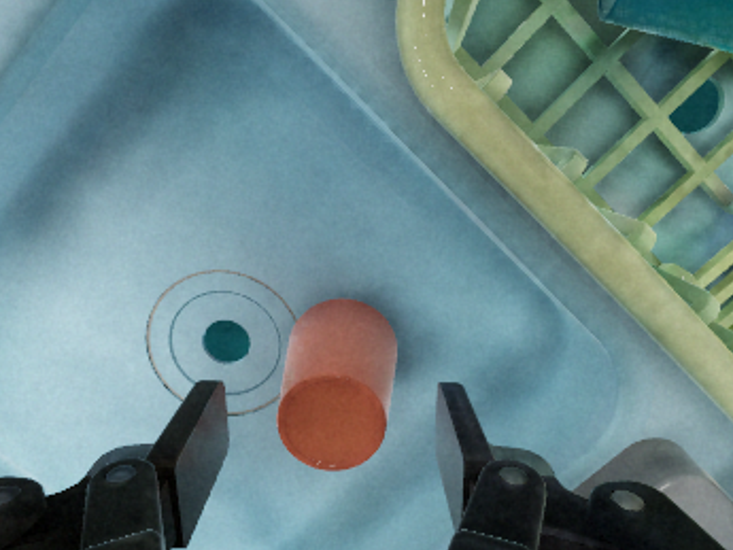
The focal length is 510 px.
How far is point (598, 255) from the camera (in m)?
0.115
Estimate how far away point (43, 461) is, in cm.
20.5
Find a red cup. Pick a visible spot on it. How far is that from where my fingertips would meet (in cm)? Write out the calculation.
Where the fingertips would meet: pixel (331, 403), depth ~ 14.4 cm
Red cup: pixel (326, 372), depth ~ 13.9 cm
Forward = object depth - fingertip depth = 13.9 - 14.4 = -0.5 cm
Right of the fingertips ~ -0.1 cm
Down from the fingertips ~ -0.9 cm
Straight-line distance = sqrt(forward**2 + right**2 + down**2) = sqrt((-0.5)**2 + (-0.1)**2 + (-0.9)**2) = 1.0 cm
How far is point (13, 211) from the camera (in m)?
0.172
